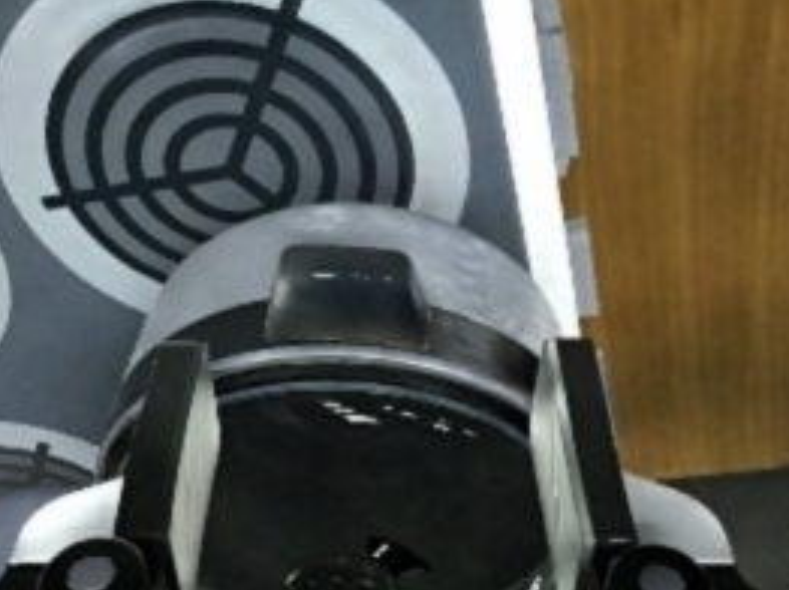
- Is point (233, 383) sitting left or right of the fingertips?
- Left.
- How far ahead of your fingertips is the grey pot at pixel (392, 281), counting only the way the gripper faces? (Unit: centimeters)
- Approx. 4.3 centimeters.
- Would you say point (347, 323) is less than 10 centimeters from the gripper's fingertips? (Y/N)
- Y.
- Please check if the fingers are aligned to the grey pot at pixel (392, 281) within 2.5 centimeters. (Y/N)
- Y.
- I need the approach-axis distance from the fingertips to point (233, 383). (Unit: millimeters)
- Approx. 39 millimeters.
